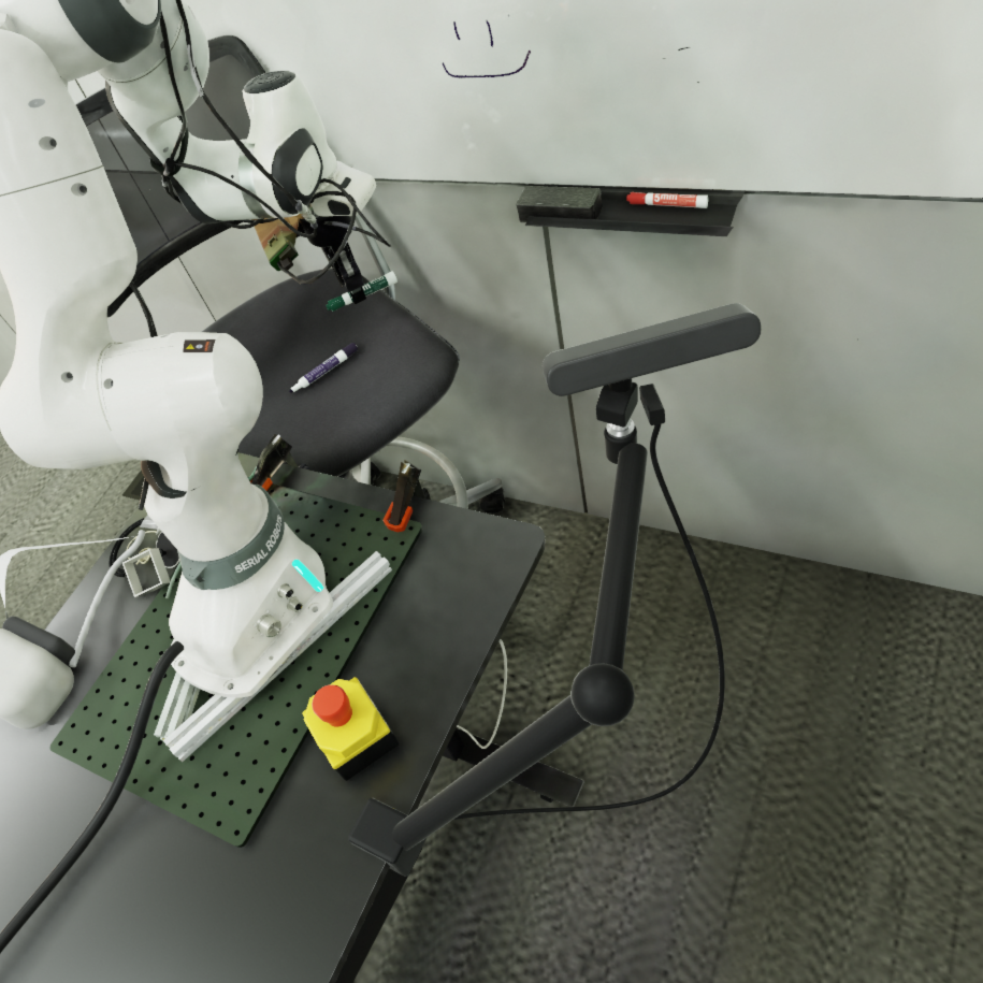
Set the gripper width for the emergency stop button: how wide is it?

0.072 m

